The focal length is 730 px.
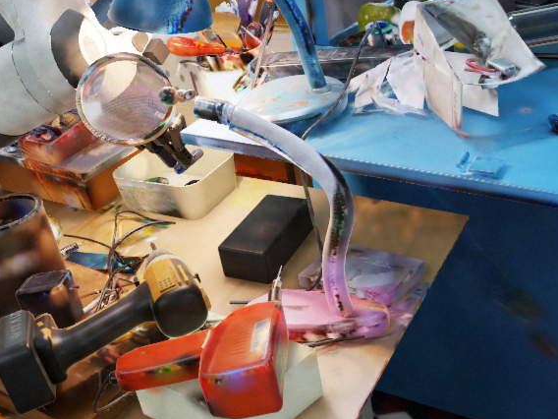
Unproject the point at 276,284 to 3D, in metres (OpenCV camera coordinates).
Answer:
(-0.002, 0.077, 0.748)

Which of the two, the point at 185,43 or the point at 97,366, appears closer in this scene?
the point at 97,366

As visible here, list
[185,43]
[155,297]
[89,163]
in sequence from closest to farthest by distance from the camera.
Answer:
[155,297]
[185,43]
[89,163]

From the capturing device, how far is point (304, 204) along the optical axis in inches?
38.11

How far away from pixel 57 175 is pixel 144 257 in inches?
9.64

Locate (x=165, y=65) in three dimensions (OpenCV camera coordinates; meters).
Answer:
(-0.199, -0.253, 1.279)

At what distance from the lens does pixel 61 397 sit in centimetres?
76.3

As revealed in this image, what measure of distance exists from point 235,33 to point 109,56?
316 mm

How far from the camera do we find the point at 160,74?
771 millimetres

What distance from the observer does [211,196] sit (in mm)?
1078

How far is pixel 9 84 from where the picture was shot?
79.4 centimetres

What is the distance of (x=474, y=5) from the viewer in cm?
80.5

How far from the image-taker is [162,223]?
1.041 m

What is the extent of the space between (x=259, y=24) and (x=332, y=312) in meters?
0.490

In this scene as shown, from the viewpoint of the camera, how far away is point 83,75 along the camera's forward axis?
0.764 m

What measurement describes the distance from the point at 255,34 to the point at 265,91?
8.75 inches

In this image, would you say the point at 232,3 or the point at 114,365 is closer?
the point at 114,365
